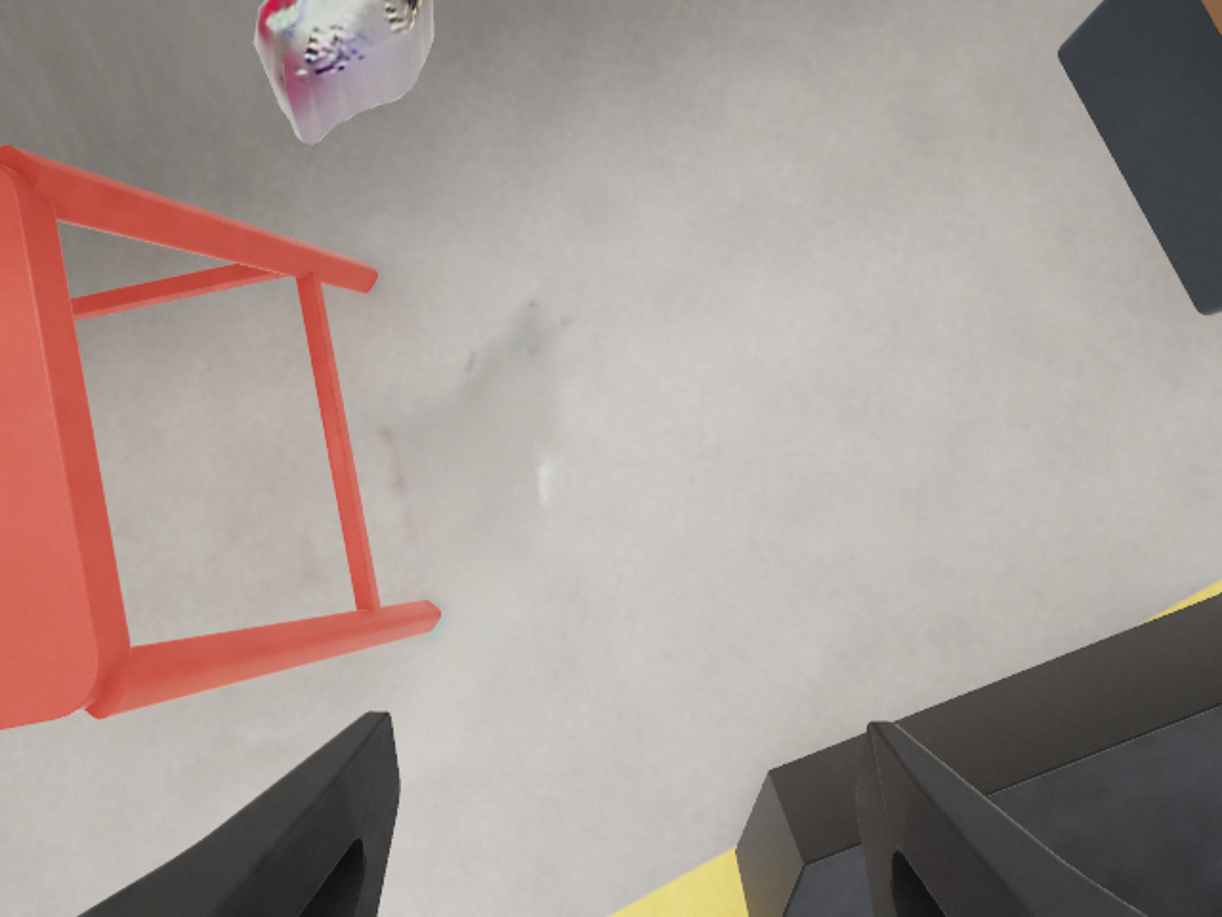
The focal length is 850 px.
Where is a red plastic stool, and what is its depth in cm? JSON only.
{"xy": [42, 430], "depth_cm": 44.6}
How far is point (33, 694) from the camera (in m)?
0.443
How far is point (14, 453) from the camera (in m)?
0.447
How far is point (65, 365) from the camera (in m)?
0.461
